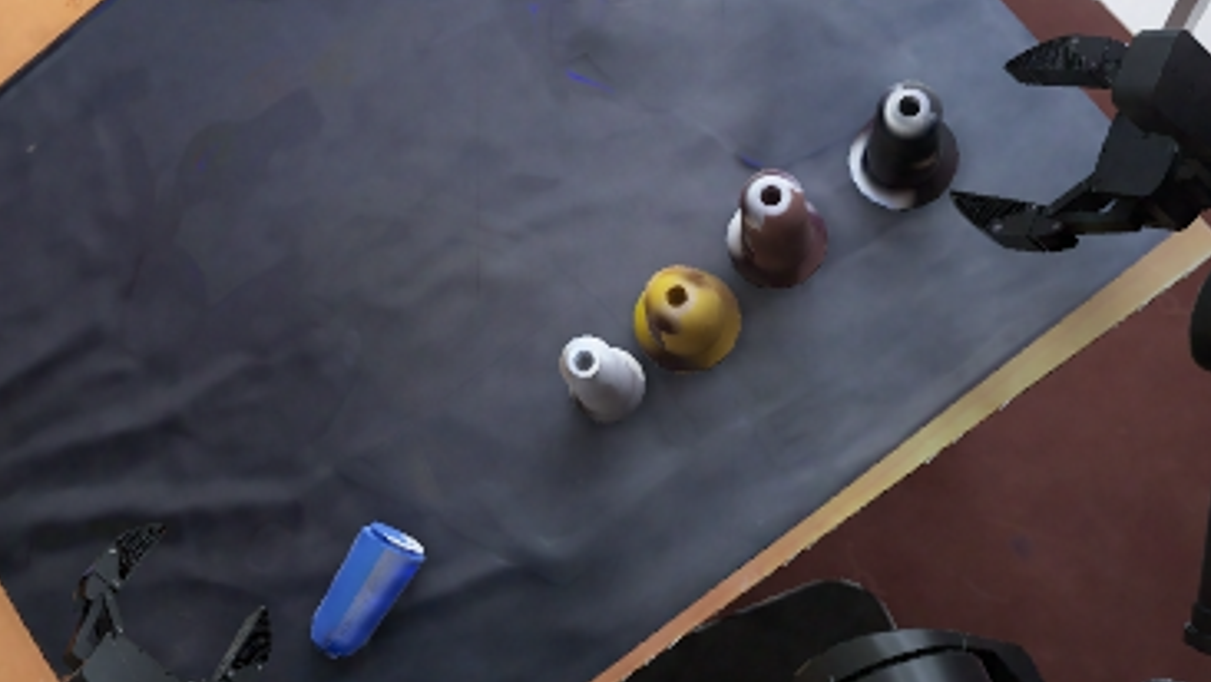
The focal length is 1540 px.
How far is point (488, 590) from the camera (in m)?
1.223
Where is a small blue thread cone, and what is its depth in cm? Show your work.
Location: (339, 610)
Endpoints: (331, 656), (400, 530)
Size in pixels = sqrt((400 - 331)^2 + (656 - 530)^2) = 144 px
Real size ≈ 11.2 cm
Depth = focal length * real size / size in pixels = 1540 * 11.2 / 144 = 119.8 cm
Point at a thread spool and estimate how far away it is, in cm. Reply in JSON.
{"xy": [610, 392], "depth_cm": 115.4}
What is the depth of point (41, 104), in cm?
139.6
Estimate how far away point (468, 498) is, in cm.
124.0
